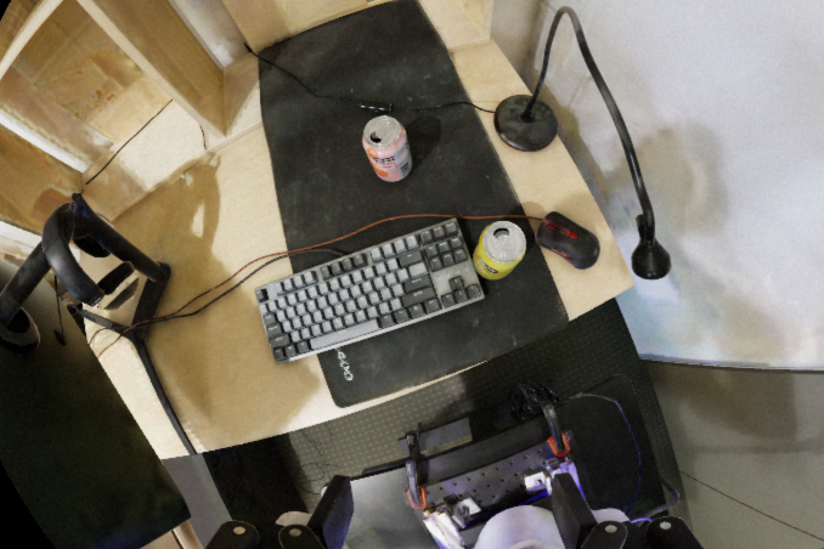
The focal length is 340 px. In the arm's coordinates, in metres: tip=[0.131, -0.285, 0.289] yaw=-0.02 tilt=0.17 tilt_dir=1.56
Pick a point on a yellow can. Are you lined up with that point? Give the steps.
Yellow can: pixel (489, 255)
Where the gripper would land: (450, 371)
Gap right in the image: about 0.047 m
Gap up in the image: about 0.158 m
Image right, in the arm's axes = (cos(yaw), sin(yaw)) = (cos(-0.02), sin(-0.02)) = (1.000, -0.020)
Image up, in the arm's axes = (-sin(yaw), cos(yaw)) = (0.020, 1.000)
Move = gap right * image right + gap up * image up = 0.047 * (1.000, -0.020) + 0.158 * (0.020, 1.000) = (0.050, 0.157) m
New position = tip + move = (0.131, -0.285) + (0.050, 0.157) = (0.181, -0.128) m
Distance to move = sqrt(0.050^2 + 0.157^2) = 0.165 m
Lined up (within 0.02 m)? 0.165 >= 0.02, so no
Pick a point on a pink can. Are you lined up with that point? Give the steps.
Pink can: pixel (393, 142)
Where the gripper would land: (450, 371)
Gap right in the image: about -0.080 m
Gap up in the image: about 0.318 m
Image right, in the arm's axes = (cos(yaw), sin(yaw)) = (cos(-0.02), sin(-0.02)) = (1.000, -0.020)
Image up, in the arm's axes = (-sin(yaw), cos(yaw)) = (0.020, 1.000)
Move = gap right * image right + gap up * image up = -0.080 * (1.000, -0.020) + 0.318 * (0.020, 1.000) = (-0.074, 0.320) m
New position = tip + move = (0.131, -0.285) + (-0.074, 0.320) = (0.057, 0.035) m
Distance to move = sqrt((-0.074)^2 + 0.320^2) = 0.328 m
Lined up (within 0.02 m)? 0.328 >= 0.02, so no
